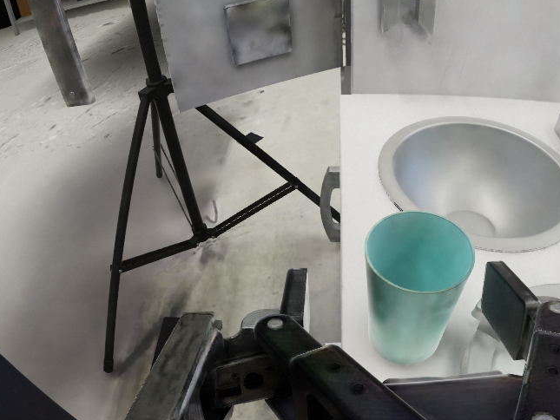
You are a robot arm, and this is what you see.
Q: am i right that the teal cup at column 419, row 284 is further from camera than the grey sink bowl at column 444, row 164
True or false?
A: false
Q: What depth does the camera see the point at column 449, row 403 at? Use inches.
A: about 3.3 in
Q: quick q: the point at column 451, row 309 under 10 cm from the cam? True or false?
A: false
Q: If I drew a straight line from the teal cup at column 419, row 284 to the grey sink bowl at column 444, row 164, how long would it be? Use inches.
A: about 7.6 in
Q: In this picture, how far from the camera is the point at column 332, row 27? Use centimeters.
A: about 60.9 cm
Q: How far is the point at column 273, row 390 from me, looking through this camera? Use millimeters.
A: about 117 mm
